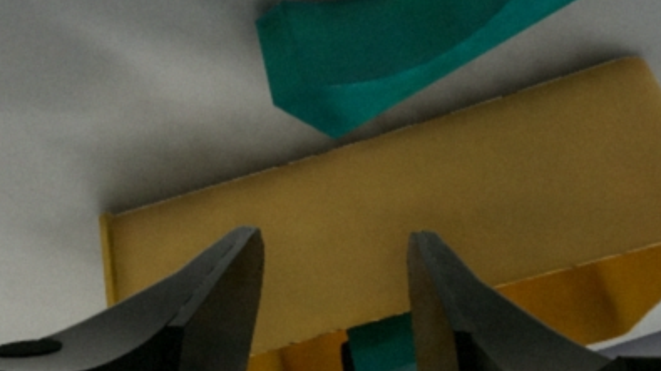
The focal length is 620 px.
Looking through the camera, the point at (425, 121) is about eight inches away.
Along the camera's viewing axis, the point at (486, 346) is three inches out.
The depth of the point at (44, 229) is nine inches.
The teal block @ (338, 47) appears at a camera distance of six inches.
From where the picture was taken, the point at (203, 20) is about six inches away.
